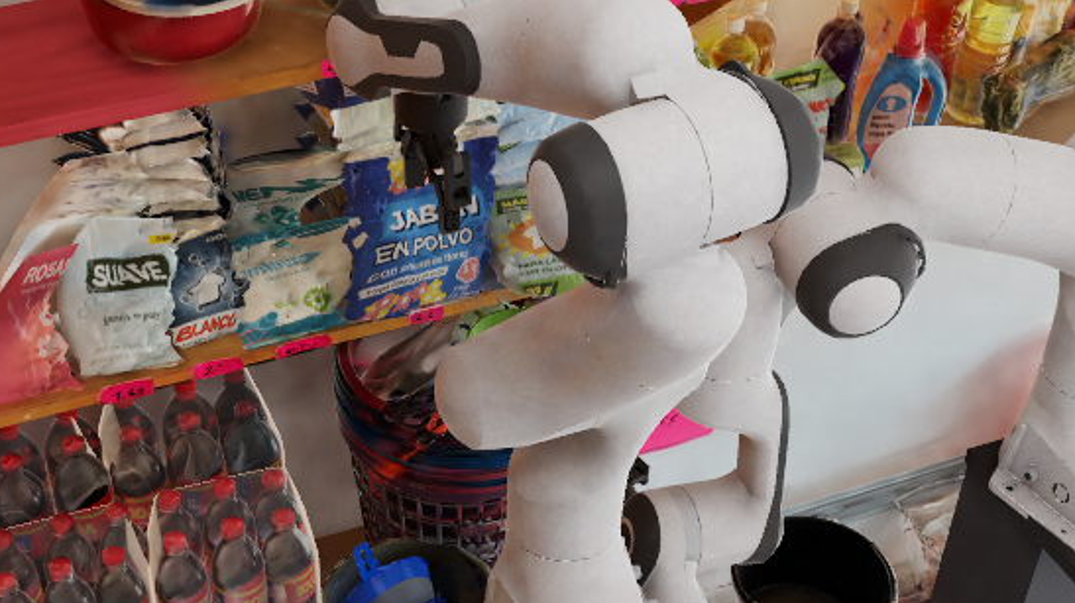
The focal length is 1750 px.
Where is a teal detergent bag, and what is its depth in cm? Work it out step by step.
Location: (262, 195)
Opposite edges: (286, 149), (286, 246)
Span in pixels = 246 - 149 = 97 px
Physical span: about 12.1 cm
Distance = focal length * physical span / span in pixels = 1750 * 12.1 / 97 = 218.3 cm
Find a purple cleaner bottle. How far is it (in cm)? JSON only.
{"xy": [846, 34], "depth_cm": 229.5}
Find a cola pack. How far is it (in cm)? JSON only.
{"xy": [79, 584], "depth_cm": 215.3}
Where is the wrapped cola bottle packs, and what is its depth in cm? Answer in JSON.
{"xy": [246, 594], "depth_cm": 222.9}
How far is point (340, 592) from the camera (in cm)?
242.7
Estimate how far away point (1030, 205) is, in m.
1.61
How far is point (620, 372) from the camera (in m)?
1.36
